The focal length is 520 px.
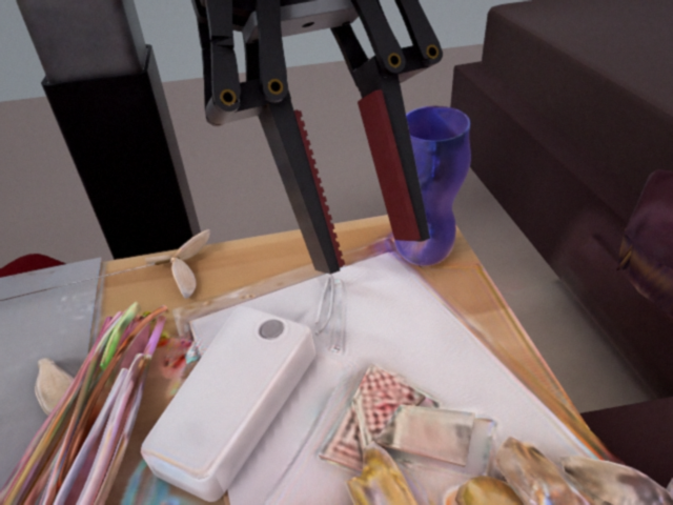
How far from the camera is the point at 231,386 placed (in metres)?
0.372

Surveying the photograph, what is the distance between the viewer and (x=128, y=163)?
880 millimetres

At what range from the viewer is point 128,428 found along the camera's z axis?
34.2 centimetres

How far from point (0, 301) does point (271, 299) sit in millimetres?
261

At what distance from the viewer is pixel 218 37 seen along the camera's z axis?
0.646ft

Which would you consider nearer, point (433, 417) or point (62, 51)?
point (433, 417)

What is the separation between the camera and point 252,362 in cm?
38.8

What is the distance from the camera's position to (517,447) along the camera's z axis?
0.332 metres

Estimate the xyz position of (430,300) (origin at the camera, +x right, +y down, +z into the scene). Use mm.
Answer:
(86, 44, 470)

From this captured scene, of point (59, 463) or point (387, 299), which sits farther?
point (387, 299)

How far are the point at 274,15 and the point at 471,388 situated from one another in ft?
0.993

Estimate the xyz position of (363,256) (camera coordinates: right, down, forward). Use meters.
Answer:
(0.027, 0.004, 0.526)

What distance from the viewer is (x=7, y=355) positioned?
440mm

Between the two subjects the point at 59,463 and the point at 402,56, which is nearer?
the point at 402,56

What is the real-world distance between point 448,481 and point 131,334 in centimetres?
25.6

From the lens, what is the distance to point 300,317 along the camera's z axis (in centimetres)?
46.1

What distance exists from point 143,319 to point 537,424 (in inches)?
12.21
